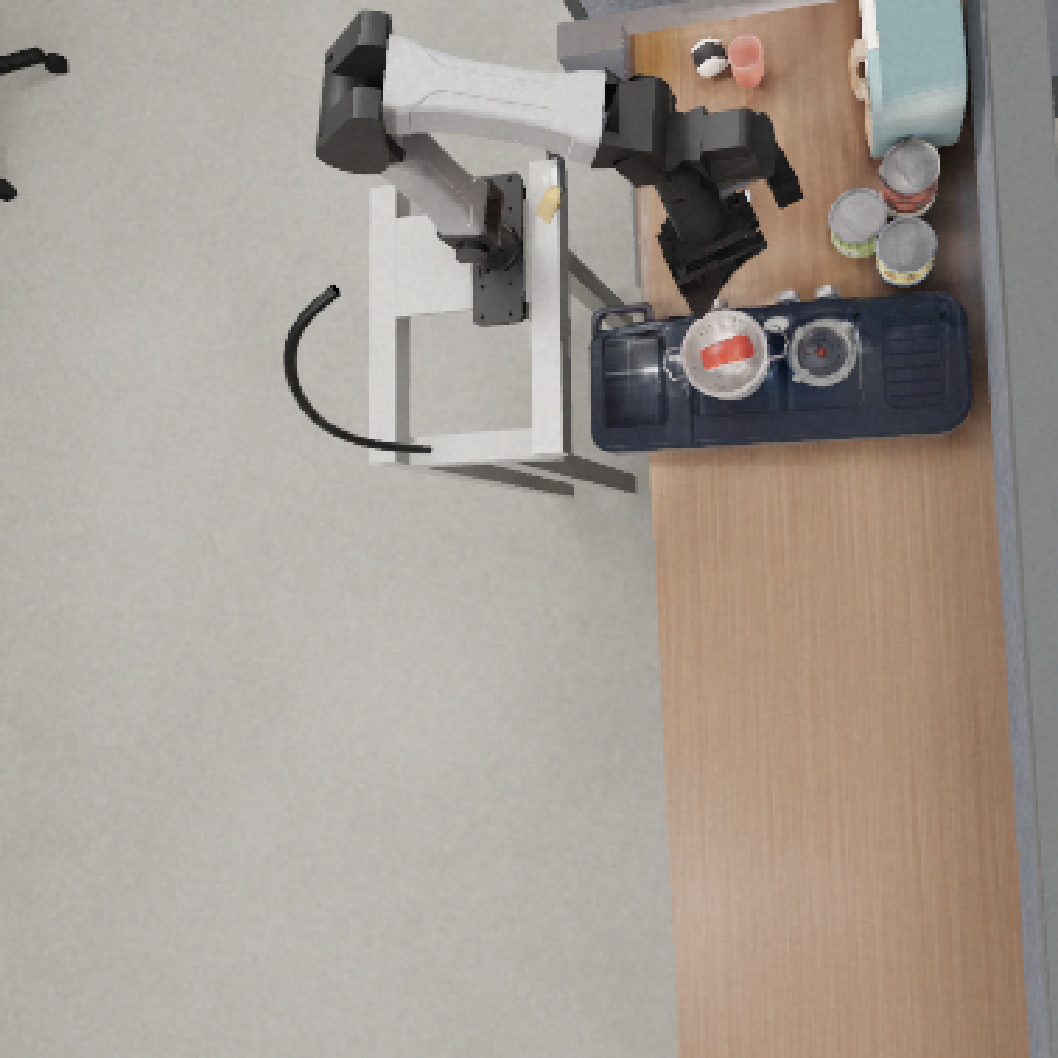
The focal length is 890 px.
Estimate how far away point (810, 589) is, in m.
1.032
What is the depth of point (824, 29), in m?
1.083
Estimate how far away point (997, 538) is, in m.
0.980
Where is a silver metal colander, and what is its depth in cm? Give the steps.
Location: (743, 376)
Edges: (696, 386), (753, 319)
Span in pixels = sqrt((753 - 696)^2 + (386 - 319)^2) = 88 px
Actual span ≈ 9.8 cm
Depth = focal length * actual span / span in pixels = 890 * 9.8 / 88 = 99.1 cm
